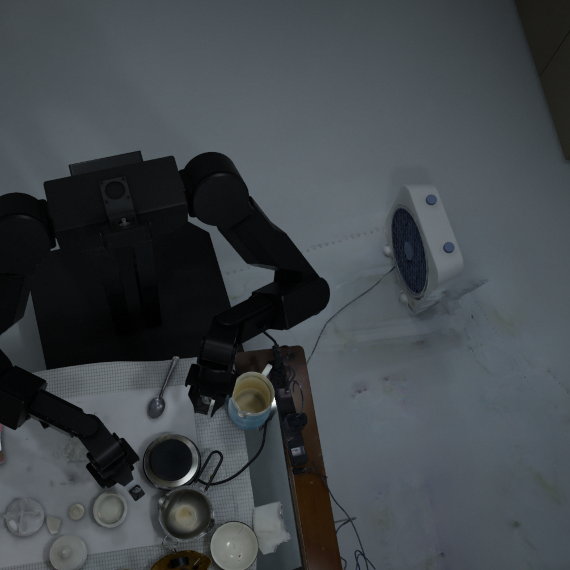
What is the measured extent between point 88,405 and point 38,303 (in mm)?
688

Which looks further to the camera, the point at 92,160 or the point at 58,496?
the point at 58,496

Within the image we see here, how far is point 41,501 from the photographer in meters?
1.904

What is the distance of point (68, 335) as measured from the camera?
2.542 meters

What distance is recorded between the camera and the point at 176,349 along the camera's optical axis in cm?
256.3

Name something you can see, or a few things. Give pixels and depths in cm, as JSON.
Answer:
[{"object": "blue water jug", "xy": [250, 392], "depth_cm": 203.4}, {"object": "off-white ribbed cylinder", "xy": [71, 548], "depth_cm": 181.9}, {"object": "small electric hot plate", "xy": [172, 451], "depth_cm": 190.2}, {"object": "white box fan", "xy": [408, 250], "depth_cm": 282.4}]

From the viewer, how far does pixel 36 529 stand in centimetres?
186.8

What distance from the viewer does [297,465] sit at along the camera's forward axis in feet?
6.538

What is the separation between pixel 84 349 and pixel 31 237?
3.408 feet

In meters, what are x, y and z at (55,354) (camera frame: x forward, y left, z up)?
(2.516, 0.715, -0.215)

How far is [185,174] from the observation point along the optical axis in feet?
5.438

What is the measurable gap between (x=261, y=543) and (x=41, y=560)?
20.02 inches

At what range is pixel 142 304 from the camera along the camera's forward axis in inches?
94.90

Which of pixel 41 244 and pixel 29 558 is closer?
pixel 41 244

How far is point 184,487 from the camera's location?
6.196ft

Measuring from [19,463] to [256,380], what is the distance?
1.962ft

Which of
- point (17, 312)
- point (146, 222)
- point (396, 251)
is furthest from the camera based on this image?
point (396, 251)

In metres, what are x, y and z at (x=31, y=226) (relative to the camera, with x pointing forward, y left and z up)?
(1.533, 0.481, 0.112)
